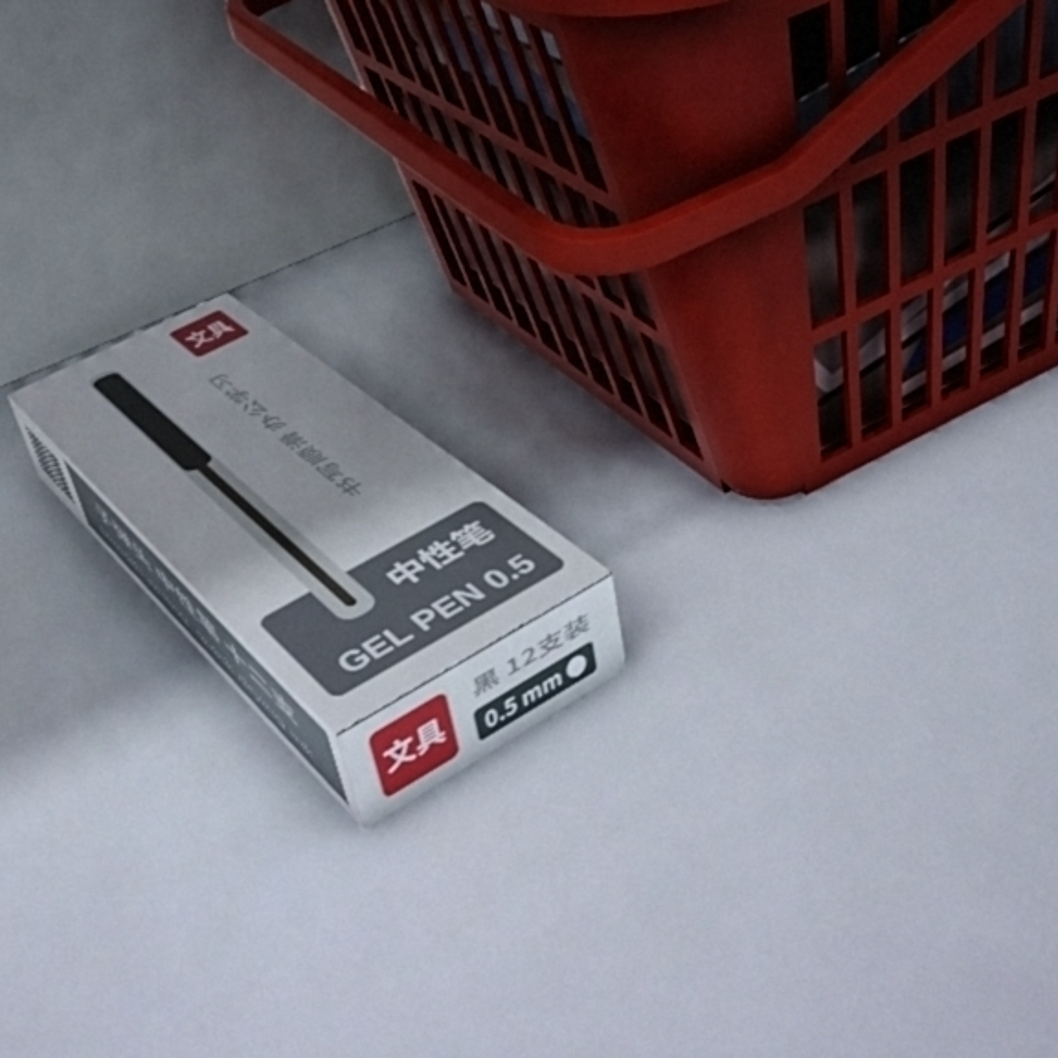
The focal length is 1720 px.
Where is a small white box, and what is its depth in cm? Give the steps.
Pixel: (265, 531)
Edge pixels: (194, 644), (422, 434)
Span in the image = sqrt((422 - 194)**2 + (644 - 434)**2) = 310 px
Real span ~ 5.9 cm
Distance = focal length * real span / span in the image = 1720 * 5.9 / 310 = 32.7 cm
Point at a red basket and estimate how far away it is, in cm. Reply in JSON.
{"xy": [671, 118], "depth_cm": 27.2}
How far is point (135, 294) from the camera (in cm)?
42.9
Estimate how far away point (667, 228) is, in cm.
27.0
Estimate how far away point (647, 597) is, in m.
0.317
